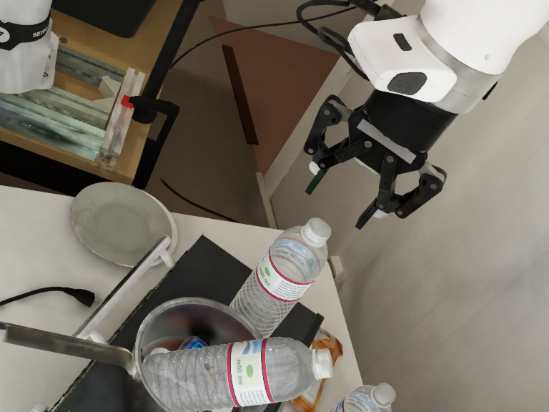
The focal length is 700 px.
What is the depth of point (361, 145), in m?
0.66
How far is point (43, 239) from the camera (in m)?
1.07
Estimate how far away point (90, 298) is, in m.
1.01
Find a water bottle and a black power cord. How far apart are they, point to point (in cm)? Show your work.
Water bottle: pixel (185, 388), depth ≈ 68.8 cm
Black power cord: pixel (78, 294), depth ≈ 100.5 cm
Gap in the image plane ≈ 20.1 cm
Depth gap = 100.5 − 68.8 = 31.7 cm
Distance = √(gap in the image plane² + depth gap²) = √(20.1² + 31.7²) = 37.5 cm
